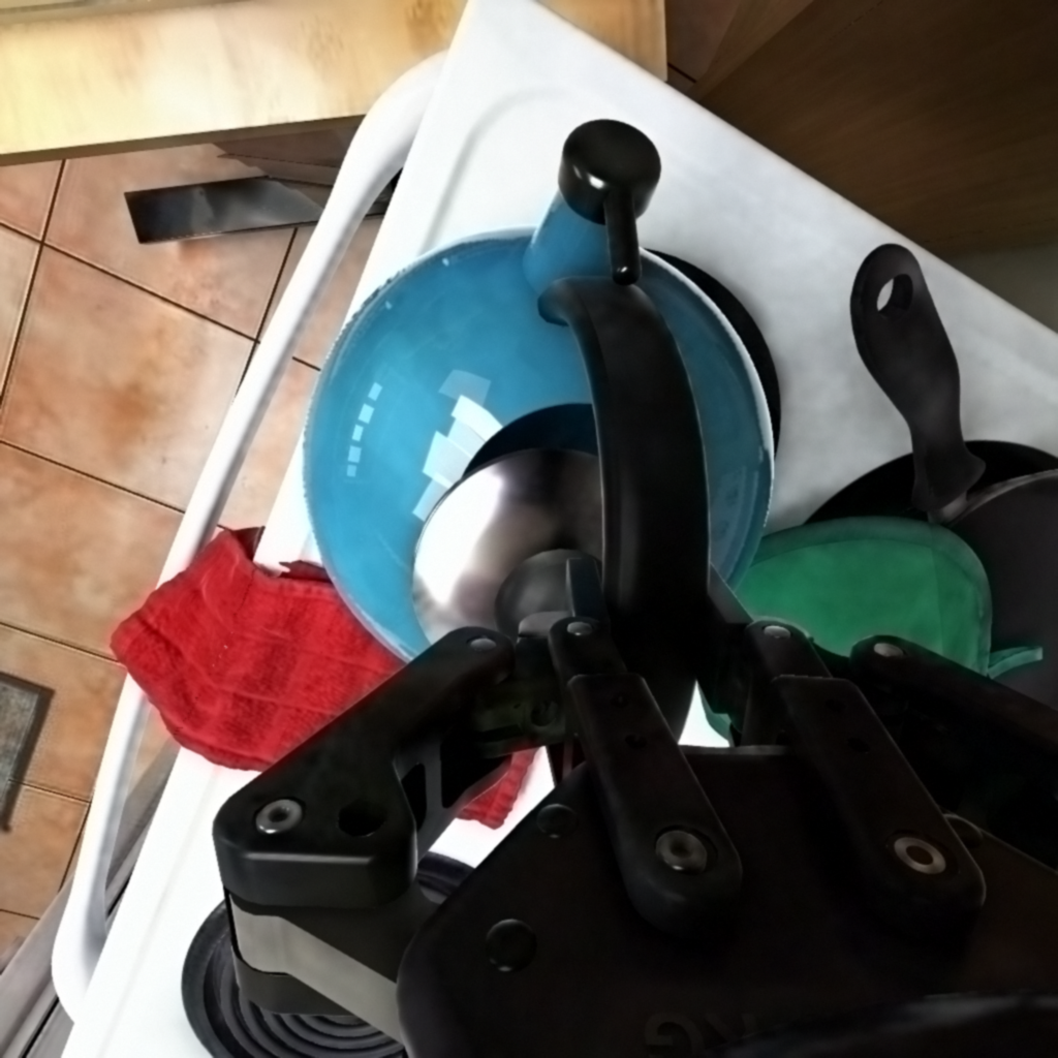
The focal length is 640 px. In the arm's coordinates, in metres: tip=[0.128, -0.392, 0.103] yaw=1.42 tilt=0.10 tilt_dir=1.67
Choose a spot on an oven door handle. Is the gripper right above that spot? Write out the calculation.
Oven door handle: at (390, 125)
Going straight down, the gripper lands at: (599, 537)
Offset right in the image ≈ -0.080 m
Offset up in the image ≈ 0.163 m
Image right, in the arm's axes = (cos(yaw), sin(yaw)) = (cos(1.42), sin(1.42)) = (0.150, 0.989)
Image up, in the arm's axes = (-sin(yaw), cos(yaw)) = (-0.989, 0.150)
Move = offset right · image right + offset up · image up = -0.080 · (0.150, 0.989) + 0.163 · (-0.989, 0.150) = (-0.173, -0.055) m
Goal = tip + move = (0.128, -0.392) + (-0.173, -0.055) = (-0.045, -0.447) m
Length of the move = √((-0.173)² + (-0.055)²) = 0.182 m
Lined up (within 0.02 m)? 0.182 ≥ 0.02, so no
